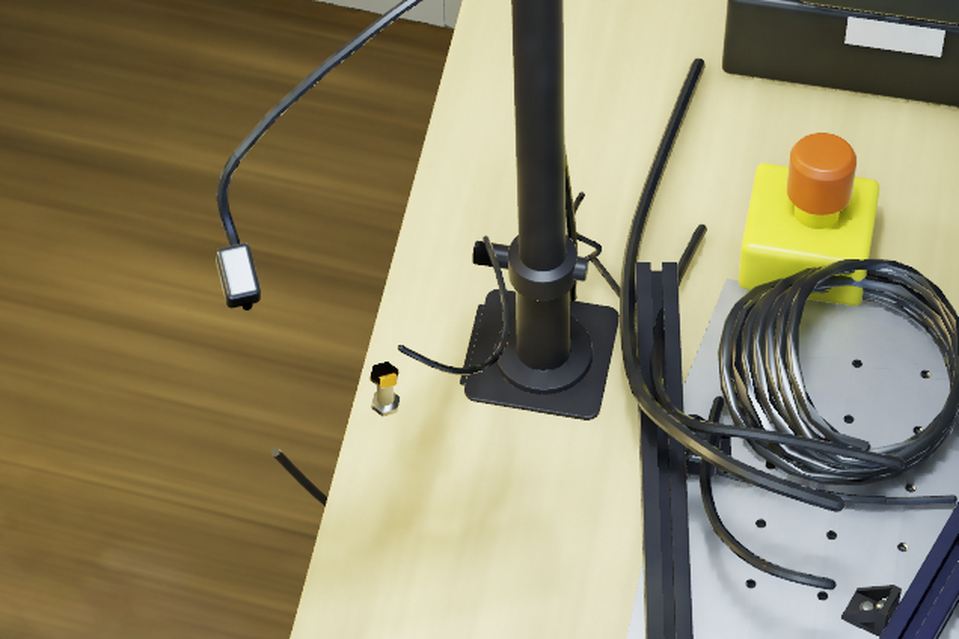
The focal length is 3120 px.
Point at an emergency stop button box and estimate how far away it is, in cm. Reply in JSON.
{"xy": [804, 223], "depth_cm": 183.9}
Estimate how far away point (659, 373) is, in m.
1.784
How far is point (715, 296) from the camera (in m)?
1.866
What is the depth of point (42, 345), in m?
2.997
